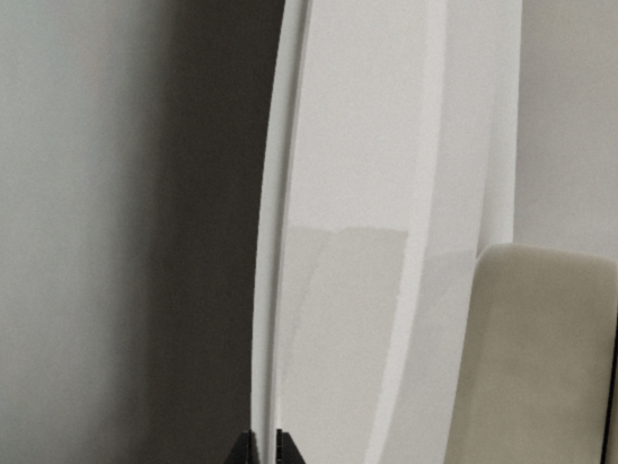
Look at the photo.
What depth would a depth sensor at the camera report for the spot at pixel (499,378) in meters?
0.509 meters.
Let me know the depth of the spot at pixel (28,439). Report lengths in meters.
0.130 meters.
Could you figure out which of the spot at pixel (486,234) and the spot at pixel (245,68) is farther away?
The spot at pixel (486,234).
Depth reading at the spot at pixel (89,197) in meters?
0.136 meters.
